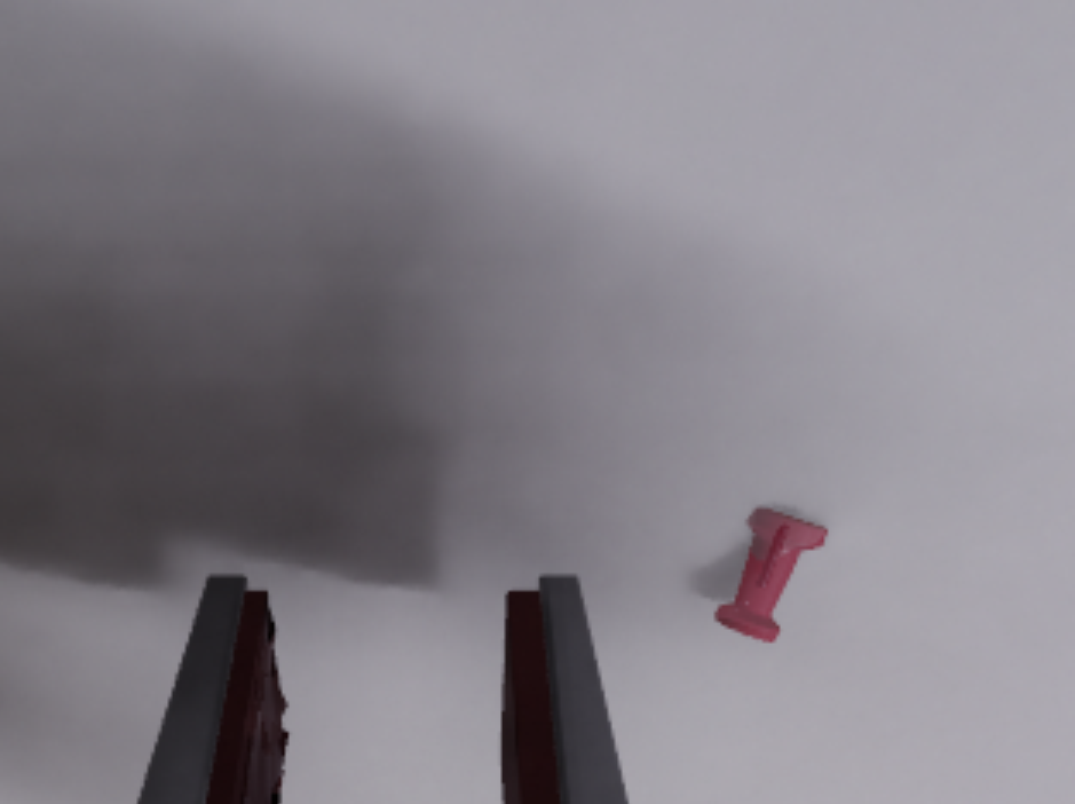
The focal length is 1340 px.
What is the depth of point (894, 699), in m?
0.161
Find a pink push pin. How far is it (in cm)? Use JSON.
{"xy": [774, 572], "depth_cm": 14.1}
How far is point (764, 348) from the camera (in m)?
0.127
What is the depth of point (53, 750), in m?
0.167
